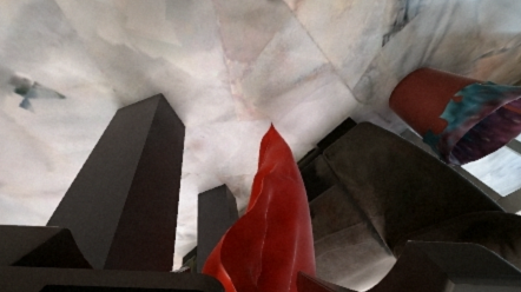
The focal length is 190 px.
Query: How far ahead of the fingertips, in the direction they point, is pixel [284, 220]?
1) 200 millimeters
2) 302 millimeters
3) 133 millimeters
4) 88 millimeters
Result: 4)
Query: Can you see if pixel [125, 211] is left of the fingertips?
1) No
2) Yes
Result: 2)
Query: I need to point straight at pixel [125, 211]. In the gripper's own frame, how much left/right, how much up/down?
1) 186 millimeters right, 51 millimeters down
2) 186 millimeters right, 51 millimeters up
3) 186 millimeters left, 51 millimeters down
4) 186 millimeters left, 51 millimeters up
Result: 3)
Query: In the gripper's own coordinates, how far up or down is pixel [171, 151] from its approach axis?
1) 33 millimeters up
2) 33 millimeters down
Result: 2)
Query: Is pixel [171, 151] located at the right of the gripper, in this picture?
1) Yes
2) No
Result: 2)
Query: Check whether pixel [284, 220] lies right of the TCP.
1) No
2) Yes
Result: 2)
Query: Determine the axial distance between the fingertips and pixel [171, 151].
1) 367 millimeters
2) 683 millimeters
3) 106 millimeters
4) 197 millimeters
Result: 1)
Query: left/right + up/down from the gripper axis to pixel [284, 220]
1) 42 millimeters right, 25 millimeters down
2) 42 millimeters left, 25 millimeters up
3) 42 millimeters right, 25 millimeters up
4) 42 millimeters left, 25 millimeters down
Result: 1)
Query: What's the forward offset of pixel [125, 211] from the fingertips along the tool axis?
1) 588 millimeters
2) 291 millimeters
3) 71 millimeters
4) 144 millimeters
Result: 4)
